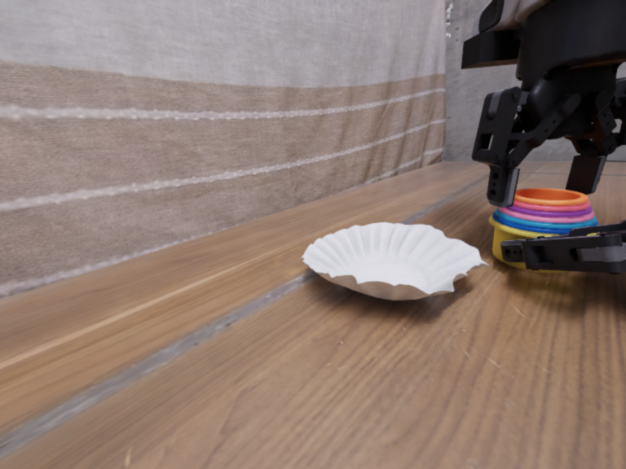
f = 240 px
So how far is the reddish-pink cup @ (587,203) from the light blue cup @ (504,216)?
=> 62mm
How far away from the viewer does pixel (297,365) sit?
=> 179mm
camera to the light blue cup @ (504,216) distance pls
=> 259mm
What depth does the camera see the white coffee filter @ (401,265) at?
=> 289mm
